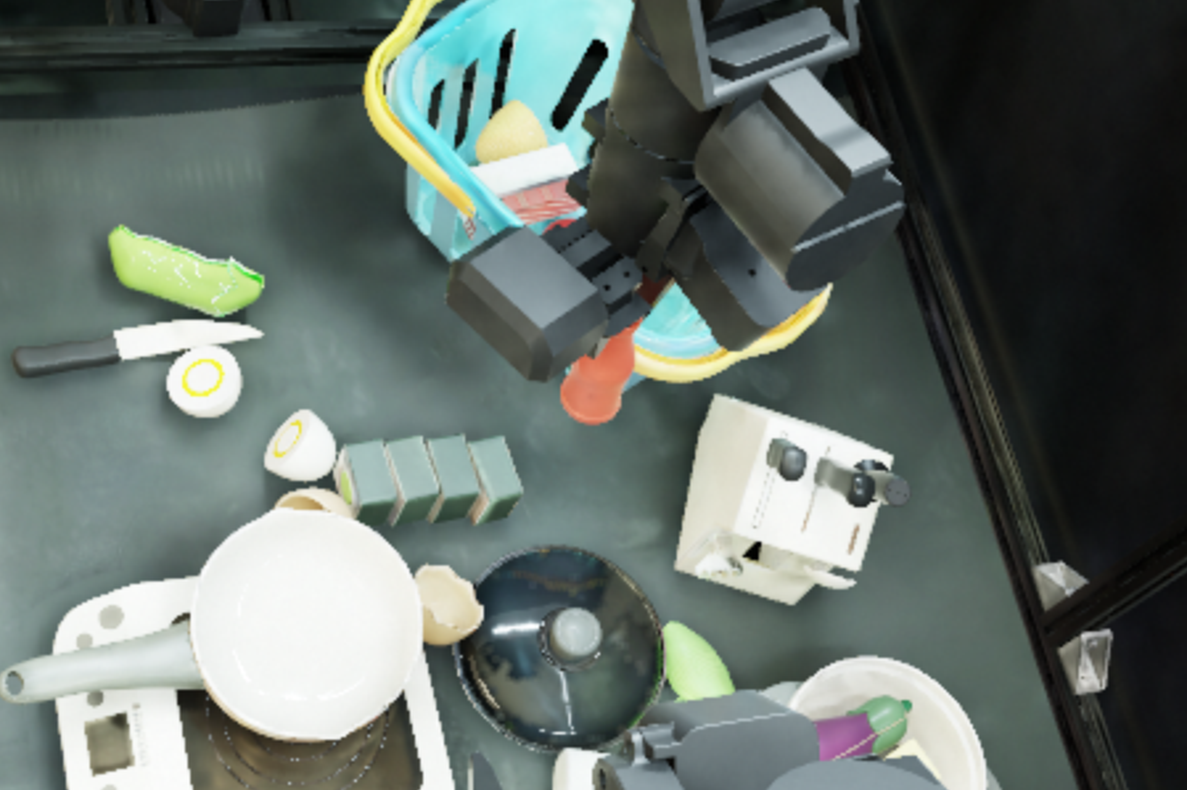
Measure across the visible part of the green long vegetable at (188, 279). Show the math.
Physical span ≈ 8.2 cm
Endpoints: (111, 253), (254, 301)
Span in pixels = √((254 − 111)² + (301 − 253)²) = 151 px
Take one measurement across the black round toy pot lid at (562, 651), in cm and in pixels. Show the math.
Physical span ≈ 11.7 cm
Endpoints: (533, 749), (593, 552)
Span in pixels = √((593 − 533)² + (749 − 552)²) = 206 px
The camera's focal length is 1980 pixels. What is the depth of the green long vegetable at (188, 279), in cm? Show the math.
Depth = focal length × physical span / span in pixels = 1980 × 8.2 / 151 = 107.5 cm
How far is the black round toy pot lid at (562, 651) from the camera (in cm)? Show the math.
Depth = focal length × physical span / span in pixels = 1980 × 11.7 / 206 = 112.5 cm
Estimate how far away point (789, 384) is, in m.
1.201
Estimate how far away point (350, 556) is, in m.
1.019
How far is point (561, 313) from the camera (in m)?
0.806
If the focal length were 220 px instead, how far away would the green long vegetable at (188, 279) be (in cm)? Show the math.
Depth = focal length × physical span / span in pixels = 220 × 8.2 / 151 = 11.9 cm
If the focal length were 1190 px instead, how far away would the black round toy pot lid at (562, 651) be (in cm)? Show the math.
Depth = focal length × physical span / span in pixels = 1190 × 11.7 / 206 = 67.6 cm
